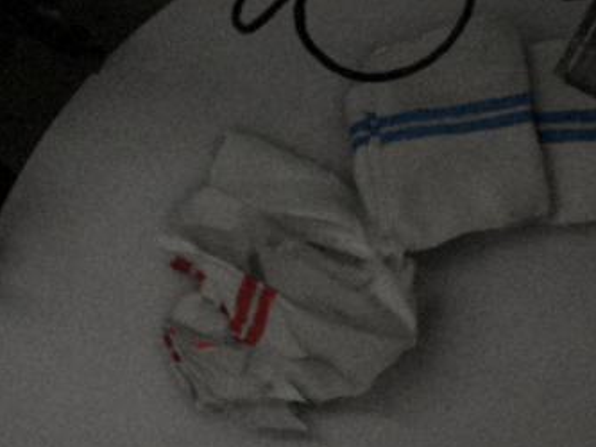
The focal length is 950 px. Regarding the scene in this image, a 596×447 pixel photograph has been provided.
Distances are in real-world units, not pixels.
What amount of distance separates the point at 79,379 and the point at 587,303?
0.407m

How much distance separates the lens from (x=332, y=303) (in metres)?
0.688

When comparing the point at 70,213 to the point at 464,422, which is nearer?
the point at 464,422

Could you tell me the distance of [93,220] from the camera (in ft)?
2.559

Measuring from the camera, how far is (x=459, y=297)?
755 mm

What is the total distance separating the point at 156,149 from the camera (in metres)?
0.792

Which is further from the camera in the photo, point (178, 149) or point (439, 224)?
point (178, 149)

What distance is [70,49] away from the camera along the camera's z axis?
76.7 cm

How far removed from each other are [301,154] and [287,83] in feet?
0.212

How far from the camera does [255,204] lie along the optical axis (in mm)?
741

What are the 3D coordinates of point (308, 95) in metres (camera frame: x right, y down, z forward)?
(0.009, -0.108, 0.797)

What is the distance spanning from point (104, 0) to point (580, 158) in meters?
1.099

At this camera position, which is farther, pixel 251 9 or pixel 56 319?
pixel 251 9

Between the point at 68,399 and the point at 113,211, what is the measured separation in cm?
15.4

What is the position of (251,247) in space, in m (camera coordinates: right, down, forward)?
(-0.034, 0.018, 0.687)

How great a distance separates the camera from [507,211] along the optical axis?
0.714 metres

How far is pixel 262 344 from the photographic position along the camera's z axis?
678 mm

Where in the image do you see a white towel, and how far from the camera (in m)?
[332,269], 0.711 m
